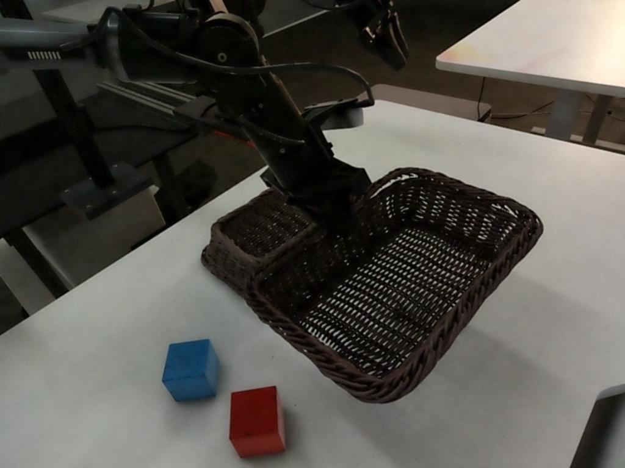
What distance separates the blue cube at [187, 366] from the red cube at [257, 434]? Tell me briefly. I get 4.7 in.
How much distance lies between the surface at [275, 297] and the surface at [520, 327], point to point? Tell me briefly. Roughly 12.6 in.
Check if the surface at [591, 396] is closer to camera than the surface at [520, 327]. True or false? True
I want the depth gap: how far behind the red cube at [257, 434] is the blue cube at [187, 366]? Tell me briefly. That's about 2.6 in.
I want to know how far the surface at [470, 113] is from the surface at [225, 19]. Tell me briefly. I get 75.7 in.
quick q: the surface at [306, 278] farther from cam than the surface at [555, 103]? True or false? False
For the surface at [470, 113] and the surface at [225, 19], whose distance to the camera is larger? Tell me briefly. The surface at [470, 113] is the more distant one.
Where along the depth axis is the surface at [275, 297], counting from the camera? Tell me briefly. The depth is 16.7 in.
